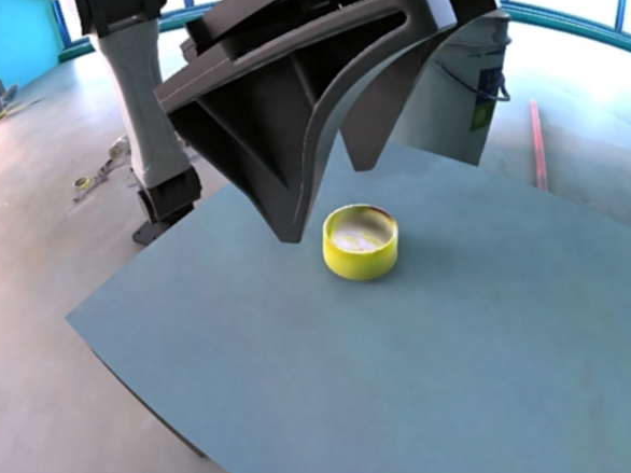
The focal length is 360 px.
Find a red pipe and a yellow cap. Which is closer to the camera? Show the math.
Red pipe: pixel (538, 140), depth: about 63.8 cm
Yellow cap: pixel (370, 240), depth: about 18.4 cm
Compare the depths: 18.4 < 63.8
Answer: yellow cap
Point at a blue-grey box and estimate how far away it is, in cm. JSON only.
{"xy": [445, 425], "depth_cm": 11.4}
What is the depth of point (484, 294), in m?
0.15
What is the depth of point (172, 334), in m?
0.16
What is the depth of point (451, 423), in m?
0.11
